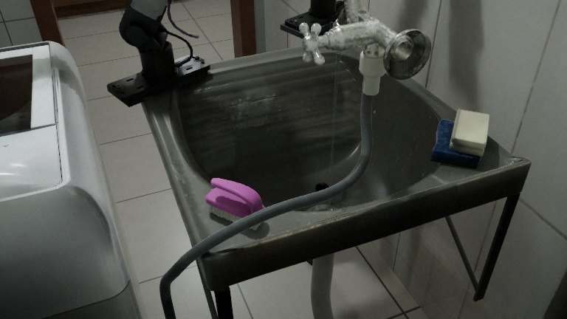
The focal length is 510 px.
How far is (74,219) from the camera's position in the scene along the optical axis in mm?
553

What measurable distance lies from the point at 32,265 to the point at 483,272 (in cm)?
72.0

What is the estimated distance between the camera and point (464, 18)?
1.118 meters

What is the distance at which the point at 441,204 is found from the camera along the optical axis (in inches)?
28.67

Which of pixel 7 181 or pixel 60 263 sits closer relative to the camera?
pixel 7 181

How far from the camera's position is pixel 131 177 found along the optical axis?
2172 millimetres

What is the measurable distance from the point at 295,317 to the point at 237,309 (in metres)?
0.190

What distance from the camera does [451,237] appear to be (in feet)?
4.480

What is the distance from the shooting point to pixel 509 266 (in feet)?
3.858

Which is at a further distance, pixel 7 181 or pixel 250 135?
pixel 250 135

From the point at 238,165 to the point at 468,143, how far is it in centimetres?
43.9

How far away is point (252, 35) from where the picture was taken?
236.6 centimetres

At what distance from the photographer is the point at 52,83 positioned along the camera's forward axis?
82.4 cm

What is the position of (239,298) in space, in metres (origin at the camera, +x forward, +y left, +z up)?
(1.658, 0.144, -0.456)

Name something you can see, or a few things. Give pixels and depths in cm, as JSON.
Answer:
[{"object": "soap bar", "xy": [465, 132], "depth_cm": 77.9}, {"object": "blue sponge", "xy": [458, 158], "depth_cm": 77.5}, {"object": "pink scrub brush", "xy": [231, 198], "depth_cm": 69.0}, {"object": "hose", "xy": [230, 229], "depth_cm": 60.9}, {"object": "tap handle", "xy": [312, 38], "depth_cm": 56.2}, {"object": "chrome tap", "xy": [390, 45], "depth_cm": 53.4}]

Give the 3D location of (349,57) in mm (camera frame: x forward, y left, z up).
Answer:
(1098, -143, 222)

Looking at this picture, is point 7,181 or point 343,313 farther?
point 343,313

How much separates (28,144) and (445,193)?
55.4cm
